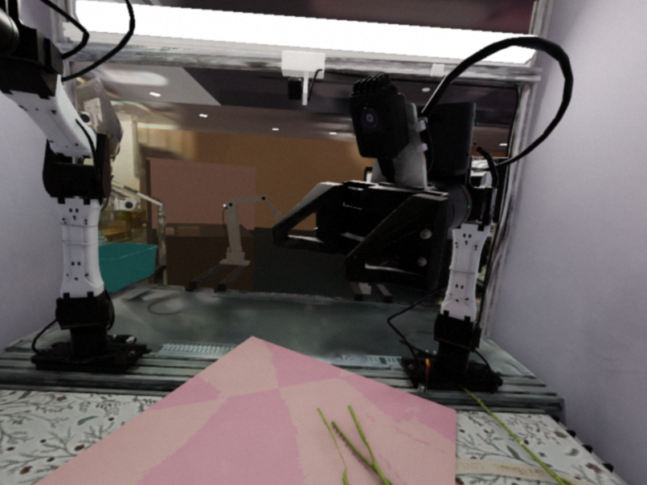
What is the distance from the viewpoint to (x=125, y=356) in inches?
24.10

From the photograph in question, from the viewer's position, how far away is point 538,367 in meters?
0.714

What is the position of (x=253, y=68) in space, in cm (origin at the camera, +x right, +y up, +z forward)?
(-18.0, 44.2, 73.3)

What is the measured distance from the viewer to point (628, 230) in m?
0.538

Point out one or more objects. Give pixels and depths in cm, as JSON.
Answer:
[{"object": "cream ribbon", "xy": [506, 469], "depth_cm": 45.3}]

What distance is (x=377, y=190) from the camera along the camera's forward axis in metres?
0.232

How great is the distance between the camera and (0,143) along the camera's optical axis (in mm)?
603

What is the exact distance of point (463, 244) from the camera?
1.896 feet

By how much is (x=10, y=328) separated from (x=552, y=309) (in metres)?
1.258

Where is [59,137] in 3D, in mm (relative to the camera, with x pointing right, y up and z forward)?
(-442, 175, 469)

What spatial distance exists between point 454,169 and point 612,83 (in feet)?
1.927

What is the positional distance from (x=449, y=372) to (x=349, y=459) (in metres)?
0.306

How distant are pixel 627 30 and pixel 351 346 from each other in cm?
85.7

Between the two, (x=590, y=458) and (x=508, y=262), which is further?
(x=508, y=262)

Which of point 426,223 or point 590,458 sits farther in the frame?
point 590,458

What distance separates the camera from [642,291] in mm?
510

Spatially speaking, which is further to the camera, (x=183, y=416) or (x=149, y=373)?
(x=149, y=373)

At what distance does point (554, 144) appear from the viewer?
713 millimetres
